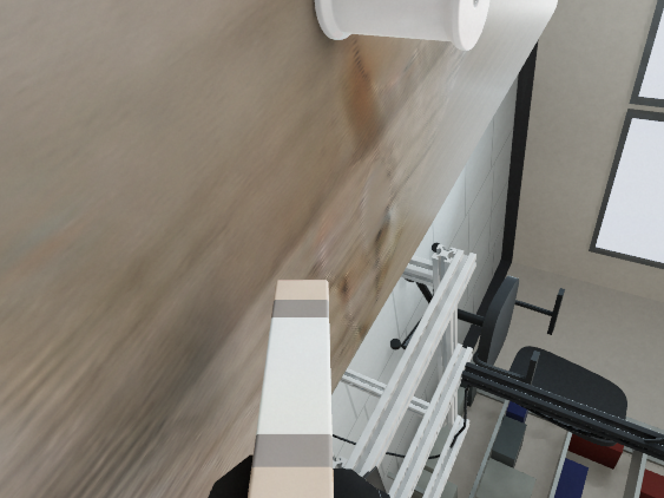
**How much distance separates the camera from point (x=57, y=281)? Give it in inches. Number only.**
4.6

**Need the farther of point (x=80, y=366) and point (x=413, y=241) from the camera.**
point (x=413, y=241)

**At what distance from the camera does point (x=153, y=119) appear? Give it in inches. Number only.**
5.0

